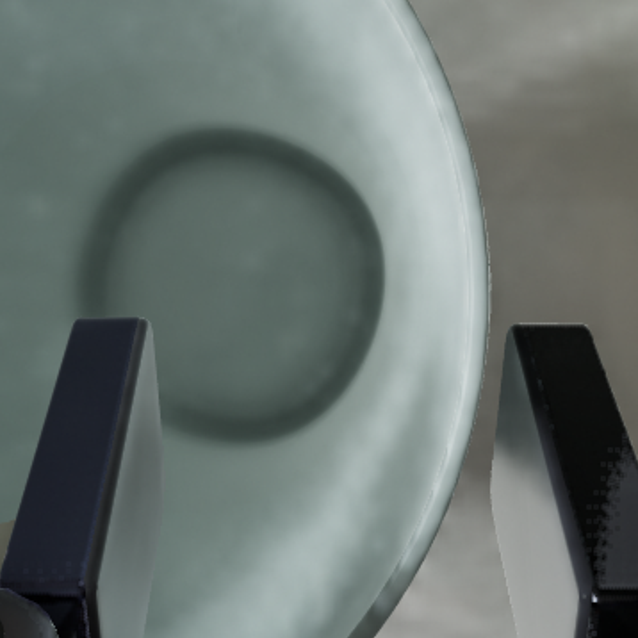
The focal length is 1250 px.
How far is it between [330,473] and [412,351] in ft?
0.087

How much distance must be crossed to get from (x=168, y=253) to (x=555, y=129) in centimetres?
7.6

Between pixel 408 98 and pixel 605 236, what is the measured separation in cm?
12.8

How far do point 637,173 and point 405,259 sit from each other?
0.087 m

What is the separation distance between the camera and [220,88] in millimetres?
190

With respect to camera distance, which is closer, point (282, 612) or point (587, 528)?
point (587, 528)

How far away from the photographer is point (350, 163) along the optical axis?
19.2cm

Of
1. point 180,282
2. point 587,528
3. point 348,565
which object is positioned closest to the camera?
point 587,528

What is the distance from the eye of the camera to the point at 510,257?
0.236 meters

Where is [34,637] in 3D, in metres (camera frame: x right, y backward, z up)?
(-0.017, -0.074, -0.019)

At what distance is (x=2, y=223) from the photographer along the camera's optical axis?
19.2cm

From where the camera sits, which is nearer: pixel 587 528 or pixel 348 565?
pixel 587 528

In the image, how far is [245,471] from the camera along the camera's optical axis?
19.9 centimetres

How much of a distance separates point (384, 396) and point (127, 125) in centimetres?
7.3

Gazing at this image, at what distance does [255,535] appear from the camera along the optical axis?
161 millimetres

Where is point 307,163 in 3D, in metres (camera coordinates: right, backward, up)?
(-0.002, -0.219, 0.028)

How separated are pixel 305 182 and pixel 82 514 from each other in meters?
0.140

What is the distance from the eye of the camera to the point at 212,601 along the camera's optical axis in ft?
0.466

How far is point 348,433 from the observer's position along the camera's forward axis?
17.4 centimetres

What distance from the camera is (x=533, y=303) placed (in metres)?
0.236

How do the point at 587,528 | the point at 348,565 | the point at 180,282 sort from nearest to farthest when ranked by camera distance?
1. the point at 587,528
2. the point at 348,565
3. the point at 180,282

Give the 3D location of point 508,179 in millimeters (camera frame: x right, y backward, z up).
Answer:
(36, -236, 26)
